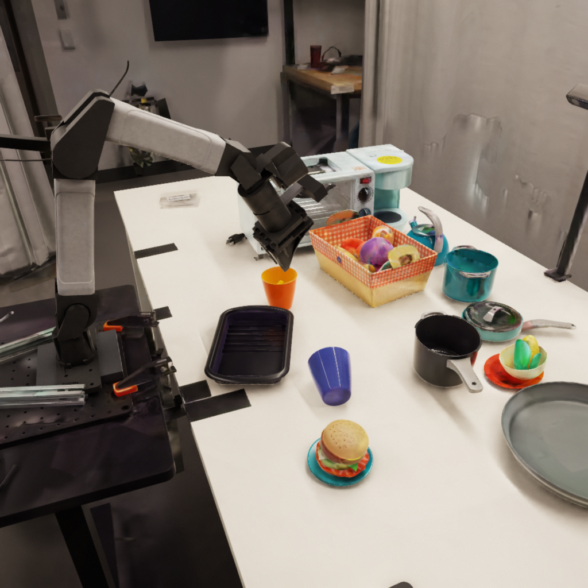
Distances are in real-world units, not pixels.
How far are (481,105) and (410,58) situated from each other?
21.27 inches

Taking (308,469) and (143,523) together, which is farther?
(143,523)

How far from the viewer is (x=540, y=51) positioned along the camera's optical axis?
179.8 centimetres

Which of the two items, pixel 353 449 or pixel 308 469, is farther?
pixel 308 469

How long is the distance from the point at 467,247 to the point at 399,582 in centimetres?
79.5

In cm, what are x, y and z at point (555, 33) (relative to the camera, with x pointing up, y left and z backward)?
(80.6, -80.9, -172.9)

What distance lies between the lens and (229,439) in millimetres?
897

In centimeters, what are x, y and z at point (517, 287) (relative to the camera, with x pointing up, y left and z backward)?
(1.4, -50.9, -127.4)

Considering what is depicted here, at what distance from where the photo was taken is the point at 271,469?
841mm

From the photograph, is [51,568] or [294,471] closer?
[294,471]

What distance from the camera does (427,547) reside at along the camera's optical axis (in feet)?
2.365

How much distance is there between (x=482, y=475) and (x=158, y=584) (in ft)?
3.401

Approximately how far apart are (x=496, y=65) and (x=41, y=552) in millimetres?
2182

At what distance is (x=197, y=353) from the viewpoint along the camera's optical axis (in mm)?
1100

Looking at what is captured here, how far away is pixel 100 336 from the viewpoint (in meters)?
1.058

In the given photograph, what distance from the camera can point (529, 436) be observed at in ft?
2.860

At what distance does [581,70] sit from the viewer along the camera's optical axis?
1.699 meters
